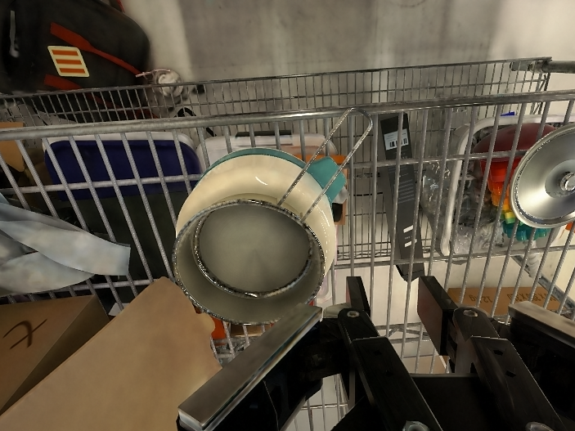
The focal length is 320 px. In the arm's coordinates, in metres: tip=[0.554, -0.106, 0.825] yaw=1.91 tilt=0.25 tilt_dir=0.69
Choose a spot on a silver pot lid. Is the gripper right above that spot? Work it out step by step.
Silver pot lid: pixel (562, 169)
Where the gripper would land: (312, 100)
Offset right in the picture ≈ 0.186 m
Offset up in the picture ≈ 0.017 m, after correcting for the viewing angle (in raw pixels, the point is below the landing spot)
Picture right, in the arm's axes = (cos(yaw), sin(yaw)) = (cos(1.91), sin(1.91)) = (-0.333, 0.943)
Picture up, in the arm's axes = (-sin(yaw), cos(yaw)) = (-0.943, -0.333)
Move = offset right * picture right + offset up * picture up = 0.186 * (-0.333, 0.943) + 0.017 * (-0.943, -0.333) = (-0.078, 0.170) m
New position = tip + move = (0.554, -0.106) + (-0.078, 0.170) = (0.476, 0.064) m
Length of the move = sqrt((-0.078)^2 + 0.170^2) = 0.187 m
Lined up (within 0.02 m)? 0.187 >= 0.02, so no
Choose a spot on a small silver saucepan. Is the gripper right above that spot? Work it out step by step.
Small silver saucepan: pixel (271, 250)
Where the gripper would land: (312, 100)
Offset right in the picture ≈ -0.068 m
Offset up in the picture ≈ -0.014 m
Picture right, in the arm's axes = (cos(yaw), sin(yaw)) = (cos(1.91), sin(1.91)) = (-0.333, 0.943)
Picture up, in the arm's axes = (-sin(yaw), cos(yaw)) = (-0.943, -0.333)
Move = offset right * picture right + offset up * picture up = -0.068 * (-0.333, 0.943) + (-0.014) * (-0.943, -0.333) = (0.036, -0.059) m
New position = tip + move = (0.554, -0.106) + (0.036, -0.059) = (0.590, -0.165) m
Length of the move = sqrt(0.036^2 + (-0.059)^2) = 0.069 m
Lined up (within 0.02 m)? 0.069 >= 0.02, so no
